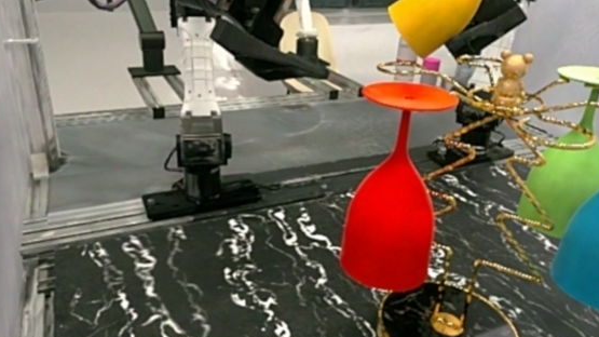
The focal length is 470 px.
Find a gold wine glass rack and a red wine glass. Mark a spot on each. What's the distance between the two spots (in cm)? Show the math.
Gold wine glass rack: pixel (419, 334), depth ≈ 53.1 cm
Red wine glass: pixel (386, 218), depth ≈ 39.2 cm
Gap in the image plane ≈ 16.4 cm
Depth gap = 53.1 - 39.2 = 13.9 cm
Straight-line distance = √(gap in the image plane² + depth gap²) = √(16.4² + 13.9²) = 21.5 cm
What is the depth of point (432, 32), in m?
0.579
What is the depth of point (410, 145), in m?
1.096
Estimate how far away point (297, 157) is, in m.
1.009
